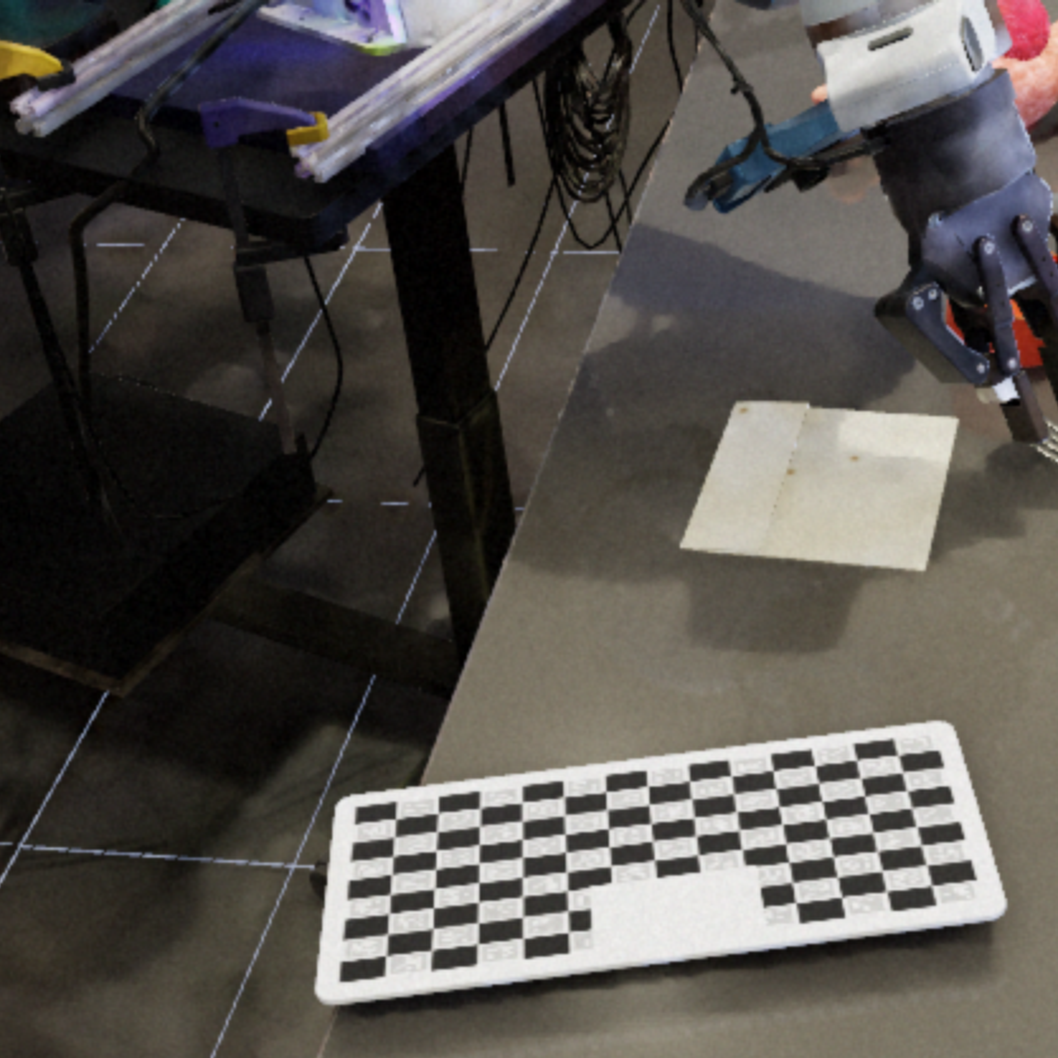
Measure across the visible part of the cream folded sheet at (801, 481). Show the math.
True size: about 12.3 cm
Edge pixels: (708, 473), (941, 495)
Size in the image = sqrt((941 - 708)^2 + (495 - 473)^2) = 234 px
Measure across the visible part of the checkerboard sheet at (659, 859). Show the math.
True size: about 27.4 cm
Edge pixels: (324, 902), (981, 818)
Size in the image = sqrt((981 - 324)^2 + (902 - 818)^2) = 662 px
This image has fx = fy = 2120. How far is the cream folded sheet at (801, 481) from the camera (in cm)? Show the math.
Depth = focal length * true size / size in the image = 2120 * 12.3 / 234 = 111.4 cm
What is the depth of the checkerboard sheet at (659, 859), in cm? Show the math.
Depth = focal length * true size / size in the image = 2120 * 27.4 / 662 = 87.7 cm
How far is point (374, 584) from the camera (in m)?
2.529
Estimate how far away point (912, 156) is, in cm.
98.3
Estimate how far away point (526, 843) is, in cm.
89.7
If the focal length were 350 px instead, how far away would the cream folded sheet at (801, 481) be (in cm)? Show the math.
Depth = focal length * true size / size in the image = 350 * 12.3 / 234 = 18.4 cm
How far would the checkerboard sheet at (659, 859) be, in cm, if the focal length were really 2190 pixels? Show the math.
Depth = focal length * true size / size in the image = 2190 * 27.4 / 662 = 90.6 cm
